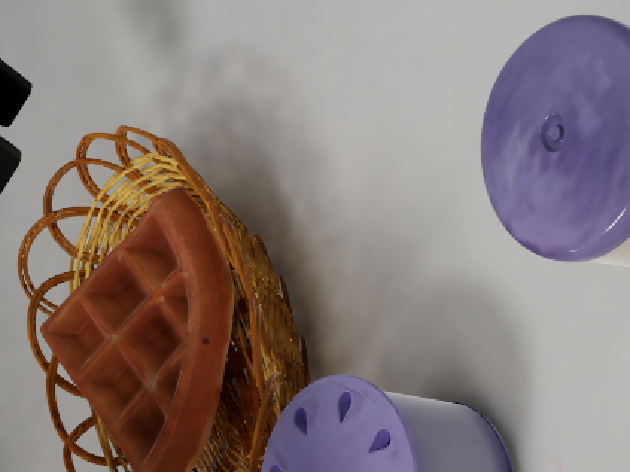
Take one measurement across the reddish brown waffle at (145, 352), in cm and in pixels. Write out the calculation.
Real size ≈ 6.9 cm
Edges: (83, 395), (233, 294)
Size in the image = √((233 − 83)² + (395 − 294)²) = 181 px
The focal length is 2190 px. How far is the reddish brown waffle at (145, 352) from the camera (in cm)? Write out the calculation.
Distance = focal length × real size ÷ size in the image = 2190 × 6.9 ÷ 181 = 83.5 cm
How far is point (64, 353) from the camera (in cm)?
82.6
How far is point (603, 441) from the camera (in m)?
0.707
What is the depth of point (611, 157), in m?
0.565
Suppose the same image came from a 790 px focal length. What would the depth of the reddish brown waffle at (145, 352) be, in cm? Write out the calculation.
Distance = focal length × real size ÷ size in the image = 790 × 6.9 ÷ 181 = 30.1 cm
